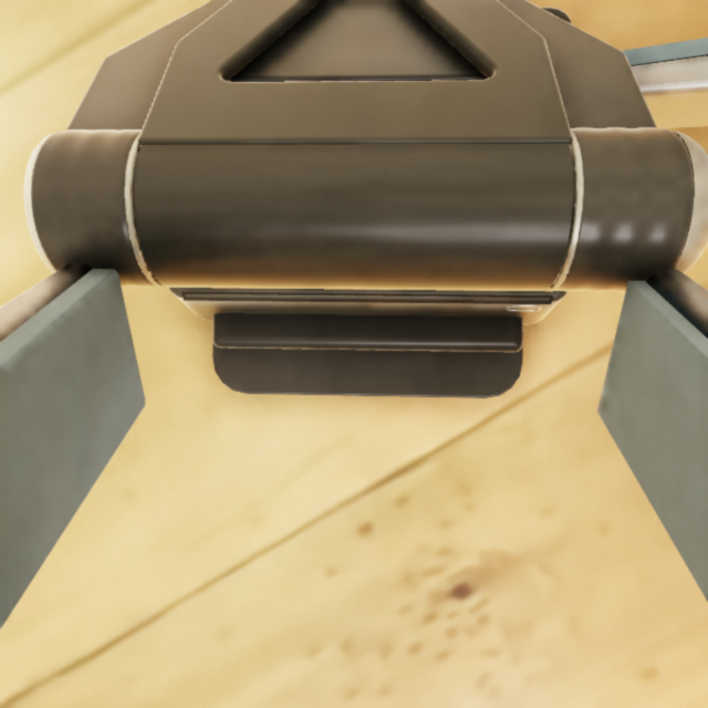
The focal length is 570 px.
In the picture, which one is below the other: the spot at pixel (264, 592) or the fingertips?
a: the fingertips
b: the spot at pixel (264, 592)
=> b: the spot at pixel (264, 592)
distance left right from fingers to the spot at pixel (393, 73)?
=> right by 0.003 metres
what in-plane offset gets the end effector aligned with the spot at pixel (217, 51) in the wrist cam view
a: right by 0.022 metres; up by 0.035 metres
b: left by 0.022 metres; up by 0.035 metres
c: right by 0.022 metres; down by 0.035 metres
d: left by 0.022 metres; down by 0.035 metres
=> b: left by 0.022 metres; up by 0.035 metres
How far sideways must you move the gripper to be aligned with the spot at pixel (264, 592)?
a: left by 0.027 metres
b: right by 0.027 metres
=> a: left by 0.027 metres
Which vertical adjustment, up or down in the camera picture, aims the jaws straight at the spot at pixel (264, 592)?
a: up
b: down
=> b: down
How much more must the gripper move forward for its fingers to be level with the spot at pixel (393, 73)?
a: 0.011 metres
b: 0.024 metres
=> b: 0.024 metres
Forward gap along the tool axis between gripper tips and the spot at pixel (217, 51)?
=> 0.022 metres
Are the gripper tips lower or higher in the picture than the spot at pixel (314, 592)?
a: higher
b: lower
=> a: higher
